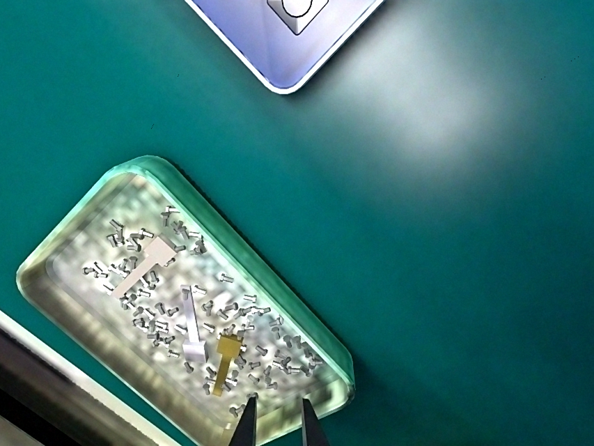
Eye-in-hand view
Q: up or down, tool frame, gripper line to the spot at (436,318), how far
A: 12 mm up
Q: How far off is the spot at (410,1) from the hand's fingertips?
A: 95 mm
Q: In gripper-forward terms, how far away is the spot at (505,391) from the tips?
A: 15 mm
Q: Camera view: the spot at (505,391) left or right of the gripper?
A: right
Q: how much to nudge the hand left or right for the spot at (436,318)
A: 45 mm to the right
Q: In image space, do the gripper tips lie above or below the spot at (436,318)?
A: below
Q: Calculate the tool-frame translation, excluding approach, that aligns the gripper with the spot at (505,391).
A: 69 mm to the right, then 13 mm down
